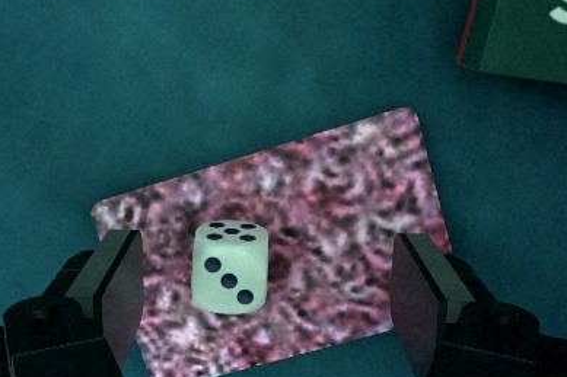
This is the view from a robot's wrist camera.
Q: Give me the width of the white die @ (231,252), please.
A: roughly 0.017 metres
